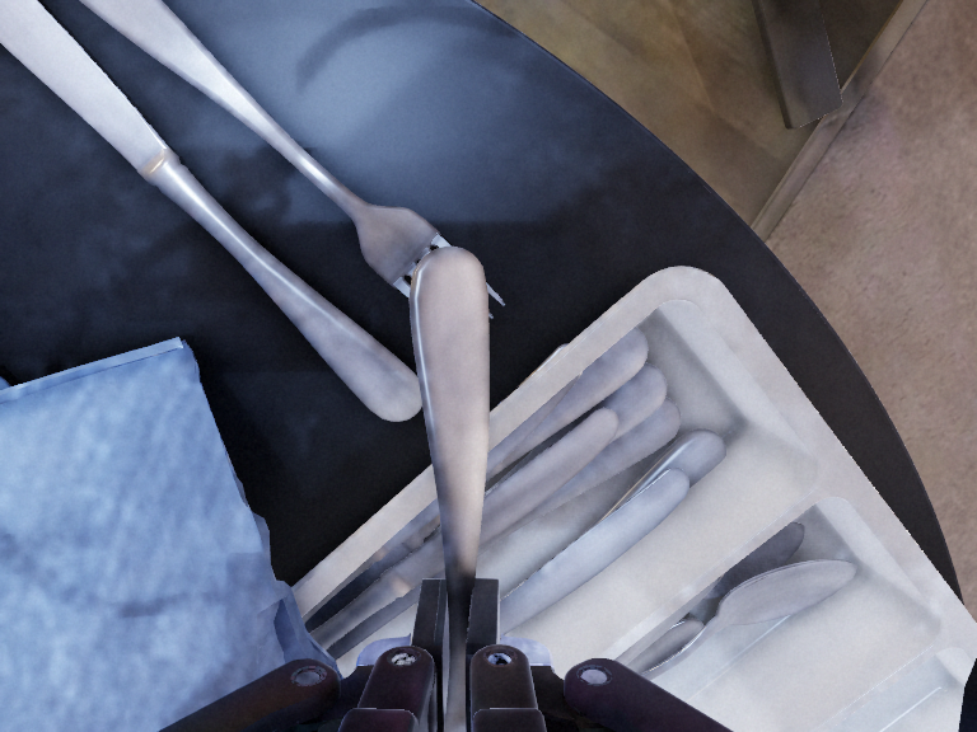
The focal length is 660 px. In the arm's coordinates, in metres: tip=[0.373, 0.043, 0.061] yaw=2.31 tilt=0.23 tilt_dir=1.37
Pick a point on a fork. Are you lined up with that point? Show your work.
Fork: at (157, 29)
Where the gripper would land: (443, 494)
Gap right in the picture ≈ -0.080 m
Gap up in the picture ≈ 0.153 m
Picture right, in the arm's axes = (cos(yaw), sin(yaw)) = (cos(2.31), sin(2.31)) = (-0.674, 0.739)
Picture up, in the arm's axes = (-sin(yaw), cos(yaw)) = (-0.739, -0.674)
Move = gap right × picture right + gap up × picture up = -0.080 × (-0.674, 0.739) + 0.153 × (-0.739, -0.674) = (-0.059, -0.162) m
New position = tip + move = (0.373, 0.043) + (-0.059, -0.162) = (0.314, -0.119) m
Length of the move = √((-0.059)² + (-0.162)²) = 0.172 m
Lined up (within 0.02 m)? 0.172 ≥ 0.02, so no
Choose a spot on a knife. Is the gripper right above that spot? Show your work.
Knife: at (540, 585)
Where the gripper would land: (443, 494)
Gap right in the picture ≈ 0.037 m
Gap up in the picture ≈ -0.045 m
Picture right, in the arm's axes = (cos(yaw), sin(yaw)) = (cos(2.31), sin(2.31)) = (-0.674, 0.739)
Picture up, in the arm's axes = (-sin(yaw), cos(yaw)) = (-0.739, -0.674)
Move = gap right × picture right + gap up × picture up = 0.037 × (-0.674, 0.739) + (-0.045) × (-0.739, -0.674) = (0.008, 0.058) m
New position = tip + move = (0.373, 0.043) + (0.008, 0.058) = (0.381, 0.101) m
Length of the move = √(0.008² + 0.058²) = 0.059 m
Lined up (within 0.02 m)? 0.059 ≥ 0.02, so no
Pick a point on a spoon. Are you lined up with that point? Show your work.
Spoon: at (758, 597)
Where the gripper would land: (443, 494)
Gap right in the picture ≈ 0.136 m
Gap up in the picture ≈ -0.066 m
Picture right, in the arm's axes = (cos(yaw), sin(yaw)) = (cos(2.31), sin(2.31)) = (-0.674, 0.739)
Picture up, in the arm's axes = (-sin(yaw), cos(yaw)) = (-0.739, -0.674)
Move = gap right × picture right + gap up × picture up = 0.136 × (-0.674, 0.739) + (-0.066) × (-0.739, -0.674) = (-0.043, 0.145) m
New position = tip + move = (0.373, 0.043) + (-0.043, 0.145) = (0.330, 0.188) m
Length of the move = √((-0.043)² + 0.145²) = 0.151 m
Lined up (within 0.02 m)? 0.151 ≥ 0.02, so no
